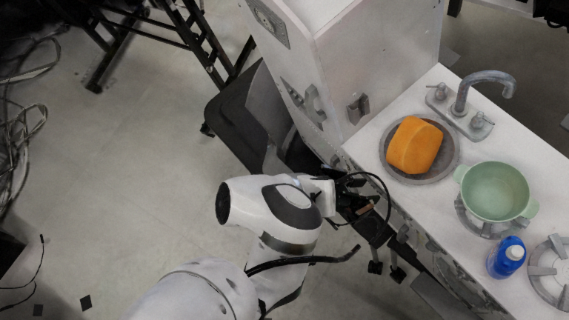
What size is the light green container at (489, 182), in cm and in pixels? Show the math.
Actual span ~ 12.0 cm
Edge pixels: (460, 196), (529, 186)
Span in the image = sqrt((529 - 460)**2 + (196 - 186)**2) = 70 px
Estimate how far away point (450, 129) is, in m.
0.981
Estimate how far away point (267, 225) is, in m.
0.688
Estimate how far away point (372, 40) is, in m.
0.808
